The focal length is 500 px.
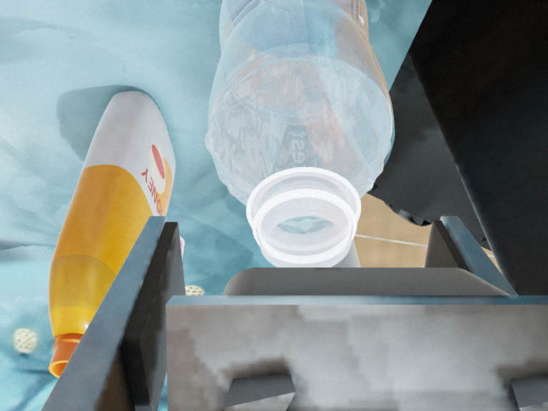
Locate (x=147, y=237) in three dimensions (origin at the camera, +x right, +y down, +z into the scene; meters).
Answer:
(-0.029, 0.007, 0.114)

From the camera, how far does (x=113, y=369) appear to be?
8.2 cm

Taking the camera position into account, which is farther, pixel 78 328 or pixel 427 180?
pixel 427 180

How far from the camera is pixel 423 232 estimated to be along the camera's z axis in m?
1.17

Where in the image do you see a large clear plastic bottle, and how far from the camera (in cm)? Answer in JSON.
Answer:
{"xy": [304, 119], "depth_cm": 17.2}

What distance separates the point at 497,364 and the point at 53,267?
0.29m

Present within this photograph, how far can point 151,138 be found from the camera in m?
0.38

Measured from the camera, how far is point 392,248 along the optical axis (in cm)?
120.6

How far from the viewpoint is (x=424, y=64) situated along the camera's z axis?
48.0cm

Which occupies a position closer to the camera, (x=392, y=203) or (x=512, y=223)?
(x=512, y=223)

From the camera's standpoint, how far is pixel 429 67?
470 millimetres

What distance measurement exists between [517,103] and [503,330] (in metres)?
0.37

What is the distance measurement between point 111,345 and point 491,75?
1.244 feet

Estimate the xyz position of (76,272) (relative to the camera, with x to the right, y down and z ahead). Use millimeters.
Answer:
(-109, 37, 277)

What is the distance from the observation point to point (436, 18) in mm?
493

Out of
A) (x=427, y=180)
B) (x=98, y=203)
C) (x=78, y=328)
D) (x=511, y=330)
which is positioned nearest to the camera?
(x=511, y=330)

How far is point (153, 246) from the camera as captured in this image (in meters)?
0.11

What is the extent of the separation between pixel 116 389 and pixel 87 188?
0.830 ft
